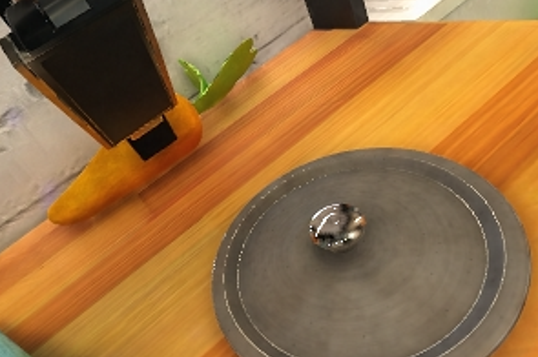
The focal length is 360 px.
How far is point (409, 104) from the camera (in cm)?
16.9
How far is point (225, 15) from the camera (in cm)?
25.8
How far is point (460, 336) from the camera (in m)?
0.088
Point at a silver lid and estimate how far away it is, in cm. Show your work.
Position in the image: (413, 261)
Edge pixels: (211, 276), (530, 276)
Apparent size = 530 - 211 = 319 px
True size ≈ 9.4 cm
Depth = focal length · true size / apparent size = 360 · 9.4 / 319 = 10.6 cm
